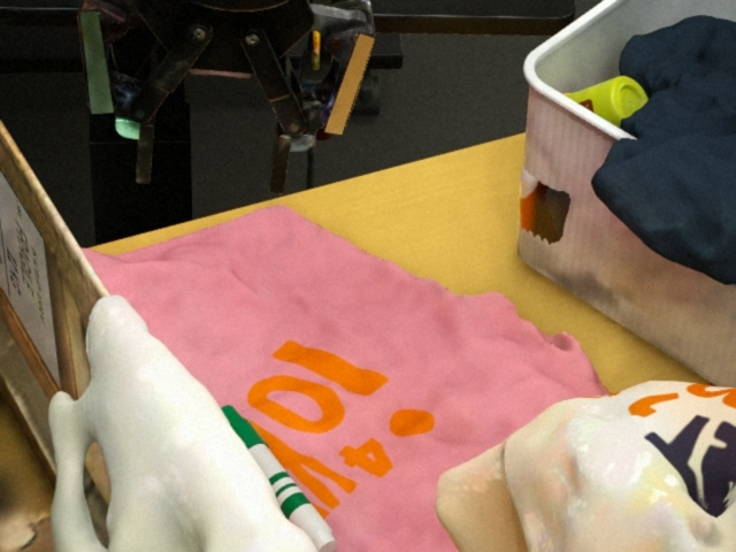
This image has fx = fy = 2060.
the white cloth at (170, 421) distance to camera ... 0.93 m.
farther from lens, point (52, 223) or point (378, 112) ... Point (378, 112).
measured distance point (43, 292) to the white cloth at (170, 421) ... 0.18 m.
